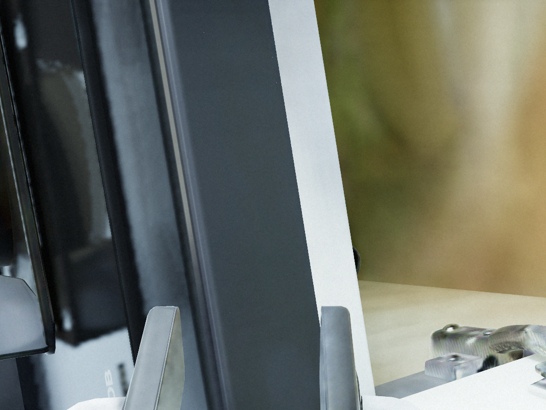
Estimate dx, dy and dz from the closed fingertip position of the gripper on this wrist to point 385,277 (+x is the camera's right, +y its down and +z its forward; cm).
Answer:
(10.0, 3.1, 47.4)

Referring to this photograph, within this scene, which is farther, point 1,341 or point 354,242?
point 354,242

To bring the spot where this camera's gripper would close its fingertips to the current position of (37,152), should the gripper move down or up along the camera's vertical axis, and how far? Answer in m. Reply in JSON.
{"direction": "up", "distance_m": 0.056}

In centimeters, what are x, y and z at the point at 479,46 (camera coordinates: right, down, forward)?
(13.5, -10.3, 50.1)

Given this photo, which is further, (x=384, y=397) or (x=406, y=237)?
(x=406, y=237)

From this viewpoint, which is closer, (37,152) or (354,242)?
(37,152)

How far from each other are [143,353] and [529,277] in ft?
1.284

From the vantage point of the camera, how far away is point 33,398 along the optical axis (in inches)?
23.20

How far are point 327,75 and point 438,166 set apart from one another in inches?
6.45

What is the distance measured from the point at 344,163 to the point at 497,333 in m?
0.363

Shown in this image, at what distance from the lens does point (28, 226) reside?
403mm

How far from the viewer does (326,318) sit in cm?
16.0

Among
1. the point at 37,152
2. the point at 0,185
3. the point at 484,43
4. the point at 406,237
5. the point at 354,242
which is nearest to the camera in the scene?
the point at 37,152

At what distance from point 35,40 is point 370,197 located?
35.8 centimetres

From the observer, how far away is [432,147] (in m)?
0.561

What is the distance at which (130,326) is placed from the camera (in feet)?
0.927

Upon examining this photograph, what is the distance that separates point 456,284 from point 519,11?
20.2 centimetres

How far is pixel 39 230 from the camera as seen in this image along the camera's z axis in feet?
1.411

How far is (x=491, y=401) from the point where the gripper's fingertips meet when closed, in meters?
0.138

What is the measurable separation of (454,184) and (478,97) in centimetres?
6.8

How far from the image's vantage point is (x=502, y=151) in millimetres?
497

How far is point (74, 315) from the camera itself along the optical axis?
0.374m

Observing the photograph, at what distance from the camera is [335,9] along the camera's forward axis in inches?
25.53

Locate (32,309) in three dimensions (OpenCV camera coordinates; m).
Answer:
(-0.131, 0.057, 0.423)

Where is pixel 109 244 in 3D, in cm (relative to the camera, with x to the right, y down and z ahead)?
(-6.1, 1.5, 28.7)

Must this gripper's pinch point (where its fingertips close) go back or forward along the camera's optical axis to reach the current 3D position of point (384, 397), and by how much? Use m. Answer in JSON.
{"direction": "back", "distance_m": 0.028}

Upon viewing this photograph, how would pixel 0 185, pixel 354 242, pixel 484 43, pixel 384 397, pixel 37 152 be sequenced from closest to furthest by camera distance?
pixel 384 397
pixel 37 152
pixel 0 185
pixel 484 43
pixel 354 242
